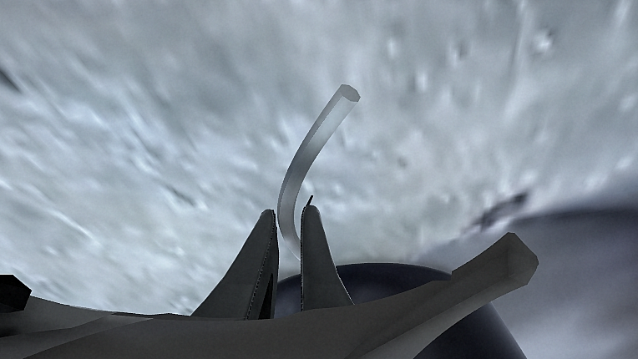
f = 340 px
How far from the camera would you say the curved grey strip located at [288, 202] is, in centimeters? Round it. 10 centimeters.
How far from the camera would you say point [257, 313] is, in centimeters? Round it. 8 centimeters.
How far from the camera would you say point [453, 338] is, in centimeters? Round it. 22 centimeters.
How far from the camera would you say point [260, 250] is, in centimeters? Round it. 9 centimeters.
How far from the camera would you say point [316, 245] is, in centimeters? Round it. 9 centimeters.
